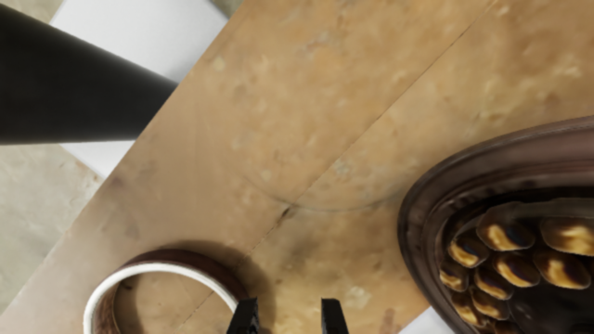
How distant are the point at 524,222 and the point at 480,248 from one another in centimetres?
2.9

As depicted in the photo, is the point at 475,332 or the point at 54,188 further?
the point at 54,188

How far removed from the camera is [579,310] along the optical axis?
9.3cm

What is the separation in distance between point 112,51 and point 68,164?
1.960 feet

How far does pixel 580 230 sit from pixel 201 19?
1.800 ft

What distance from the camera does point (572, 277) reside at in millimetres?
87

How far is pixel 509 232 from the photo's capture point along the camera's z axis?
0.099 metres

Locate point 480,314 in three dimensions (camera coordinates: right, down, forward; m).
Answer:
(0.132, 0.106, 0.133)

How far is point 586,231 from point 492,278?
57mm

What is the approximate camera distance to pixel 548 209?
0.313 ft

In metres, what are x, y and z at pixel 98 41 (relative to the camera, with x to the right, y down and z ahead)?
(-0.413, -0.262, 0.385)

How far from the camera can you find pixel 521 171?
0.336 feet

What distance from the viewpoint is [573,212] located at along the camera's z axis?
0.286 ft

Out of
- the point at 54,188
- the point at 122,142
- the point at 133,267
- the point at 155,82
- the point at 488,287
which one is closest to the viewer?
the point at 488,287

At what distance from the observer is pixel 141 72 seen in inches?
10.94

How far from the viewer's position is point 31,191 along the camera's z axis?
701 millimetres

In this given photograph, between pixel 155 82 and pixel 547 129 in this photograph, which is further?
pixel 155 82
